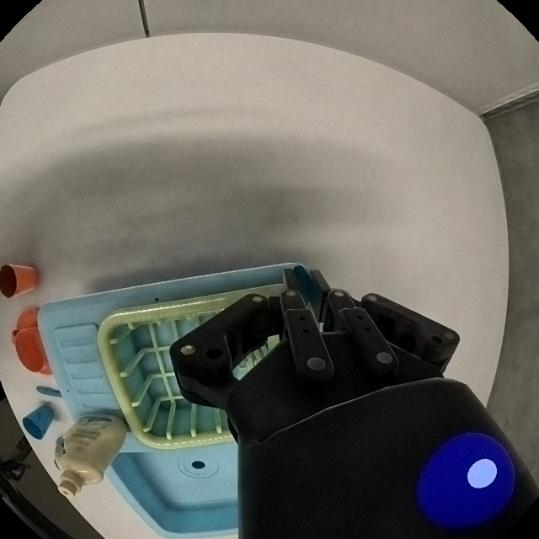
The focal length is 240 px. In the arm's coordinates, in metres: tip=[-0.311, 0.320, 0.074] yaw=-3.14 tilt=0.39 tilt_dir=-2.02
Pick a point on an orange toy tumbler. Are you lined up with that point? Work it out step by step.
Orange toy tumbler: pixel (13, 274)
Spot straight below the gripper: (287, 278)
Gap right in the picture ≈ -0.346 m
Gap up in the picture ≈ -0.004 m
Picture right, in the arm's axes = (cos(yaw), sin(yaw)) = (cos(-3.14), sin(-3.14)) = (-1.000, -0.002)
Picture up, in the arm's axes = (-sin(yaw), cos(yaw)) = (0.002, -1.000)
Move = gap right · picture right + gap up · picture up = -0.346 · (-1.000, -0.002) + (-0.004) · (0.002, -1.000) = (0.346, 0.005) m
New position = tip + move = (-0.311, 0.320) + (0.346, 0.005) = (0.035, 0.325) m
Length of the move = √(0.346² + 0.005²) = 0.346 m
Lined up (within 0.02 m)? 0.346 ≥ 0.02, so no
